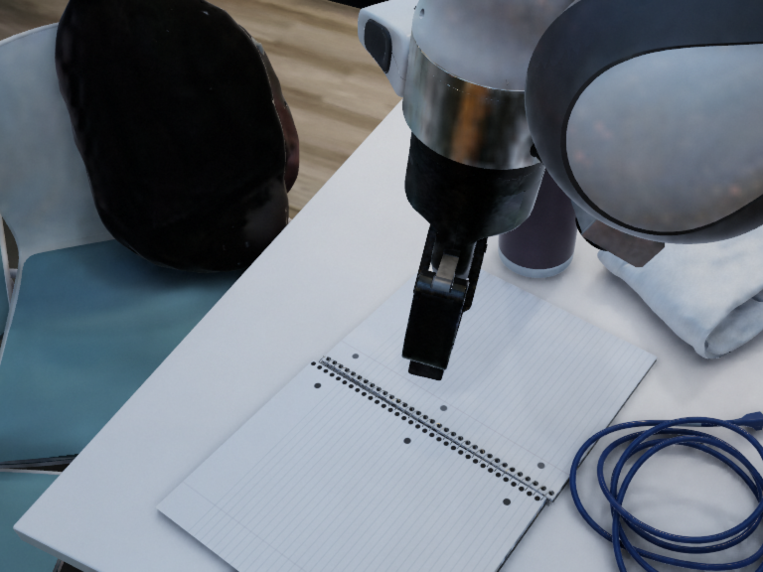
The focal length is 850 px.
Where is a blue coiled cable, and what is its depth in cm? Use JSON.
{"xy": [693, 437], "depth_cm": 73.2}
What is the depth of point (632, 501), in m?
0.74
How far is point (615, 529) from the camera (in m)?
0.70
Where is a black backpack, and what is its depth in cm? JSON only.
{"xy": [145, 71], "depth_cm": 113.9}
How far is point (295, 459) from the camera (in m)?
0.76
